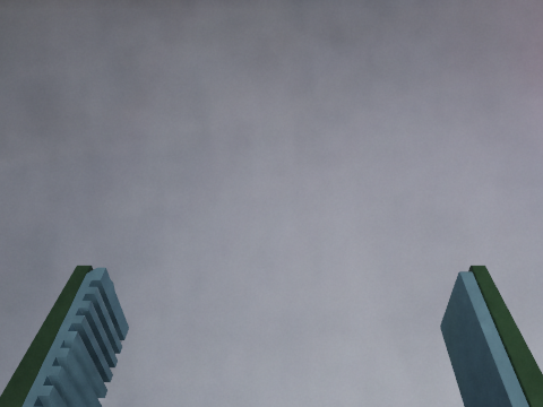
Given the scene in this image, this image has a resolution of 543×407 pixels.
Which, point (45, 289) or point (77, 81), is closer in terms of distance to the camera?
point (45, 289)

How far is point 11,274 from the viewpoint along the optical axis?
0.502 meters

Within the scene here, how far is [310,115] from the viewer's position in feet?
1.676

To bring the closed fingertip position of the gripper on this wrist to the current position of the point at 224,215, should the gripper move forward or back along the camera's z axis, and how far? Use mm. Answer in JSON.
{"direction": "forward", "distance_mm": 385}

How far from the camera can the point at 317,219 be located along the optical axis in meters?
0.493

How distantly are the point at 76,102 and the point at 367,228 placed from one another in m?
0.366

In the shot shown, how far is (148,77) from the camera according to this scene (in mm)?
528

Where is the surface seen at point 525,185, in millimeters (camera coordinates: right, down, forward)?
(286, -20, 486)

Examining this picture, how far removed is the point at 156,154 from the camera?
1.685 feet

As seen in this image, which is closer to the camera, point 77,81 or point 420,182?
point 420,182

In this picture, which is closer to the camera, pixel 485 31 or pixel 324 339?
pixel 324 339

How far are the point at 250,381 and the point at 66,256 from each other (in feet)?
0.803

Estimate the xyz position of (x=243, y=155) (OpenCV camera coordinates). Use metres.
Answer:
(-0.031, -0.055, 0.508)

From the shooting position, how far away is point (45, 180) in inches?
20.30

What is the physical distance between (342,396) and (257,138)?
0.971 feet

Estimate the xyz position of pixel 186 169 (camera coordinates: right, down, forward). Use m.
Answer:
(-0.097, -0.039, 0.509)

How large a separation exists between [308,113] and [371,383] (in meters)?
0.305

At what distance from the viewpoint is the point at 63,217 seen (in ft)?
1.668

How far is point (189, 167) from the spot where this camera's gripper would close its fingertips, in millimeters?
412

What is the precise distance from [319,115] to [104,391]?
1.439 ft

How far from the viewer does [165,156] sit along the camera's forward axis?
1.682 feet

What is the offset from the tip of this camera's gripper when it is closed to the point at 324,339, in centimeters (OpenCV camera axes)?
(5.4, 12.1, 36.0)

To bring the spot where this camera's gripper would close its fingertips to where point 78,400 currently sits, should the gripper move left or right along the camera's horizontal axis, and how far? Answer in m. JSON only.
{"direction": "left", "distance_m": 0.043}

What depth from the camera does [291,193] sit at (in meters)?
0.499
